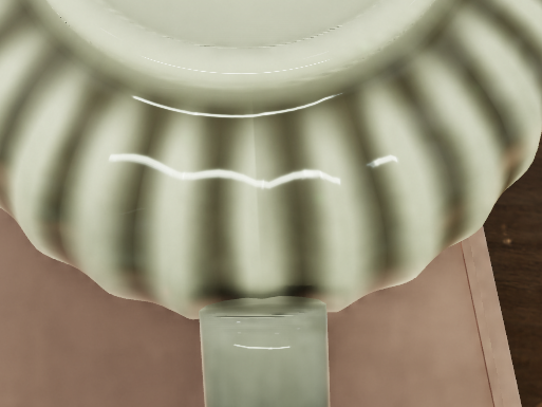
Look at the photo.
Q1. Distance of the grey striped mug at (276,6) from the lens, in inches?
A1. It's roughly 2.7 inches from the lens.

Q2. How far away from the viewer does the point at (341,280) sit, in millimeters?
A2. It's roughly 77 millimeters from the lens.

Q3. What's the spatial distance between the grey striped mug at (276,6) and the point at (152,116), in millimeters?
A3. Just about 19 millimeters.

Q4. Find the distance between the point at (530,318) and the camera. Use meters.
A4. Depth: 0.224 meters.

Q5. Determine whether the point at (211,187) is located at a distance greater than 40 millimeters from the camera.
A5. yes

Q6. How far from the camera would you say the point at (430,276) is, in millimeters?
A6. 140 millimeters.

